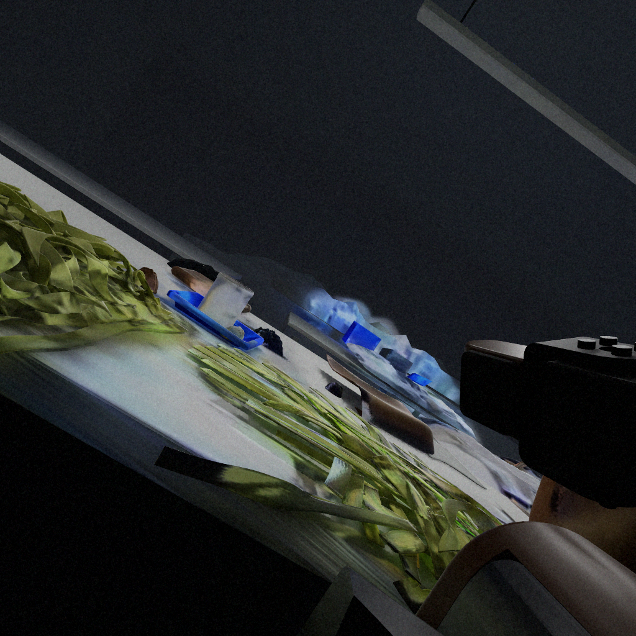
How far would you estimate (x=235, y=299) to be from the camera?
115.1 cm

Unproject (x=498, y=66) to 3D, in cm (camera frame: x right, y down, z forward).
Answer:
(60.0, -83.5, 132.5)

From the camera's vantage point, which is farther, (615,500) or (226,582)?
(226,582)

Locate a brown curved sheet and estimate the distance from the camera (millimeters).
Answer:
[402,425], 1265 millimeters

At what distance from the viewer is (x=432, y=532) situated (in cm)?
55.9

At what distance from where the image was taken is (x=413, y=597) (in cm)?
44.8

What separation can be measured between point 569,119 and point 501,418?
5.336 ft

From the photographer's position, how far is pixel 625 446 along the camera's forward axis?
0.286 ft

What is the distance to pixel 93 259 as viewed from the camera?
0.744m

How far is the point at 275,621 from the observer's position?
0.804 meters

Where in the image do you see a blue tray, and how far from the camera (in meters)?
[182, 299], 1.077 meters

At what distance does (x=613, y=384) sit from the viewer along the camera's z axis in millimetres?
89

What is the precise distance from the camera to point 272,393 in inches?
31.93

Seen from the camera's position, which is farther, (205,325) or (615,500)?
(205,325)

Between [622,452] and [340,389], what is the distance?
1252mm

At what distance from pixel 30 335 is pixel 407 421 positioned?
106.7cm

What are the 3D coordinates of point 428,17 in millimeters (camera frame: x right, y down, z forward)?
(362, -989, 1310)

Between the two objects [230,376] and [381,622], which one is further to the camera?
[230,376]

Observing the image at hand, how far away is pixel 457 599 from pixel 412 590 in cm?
53.2
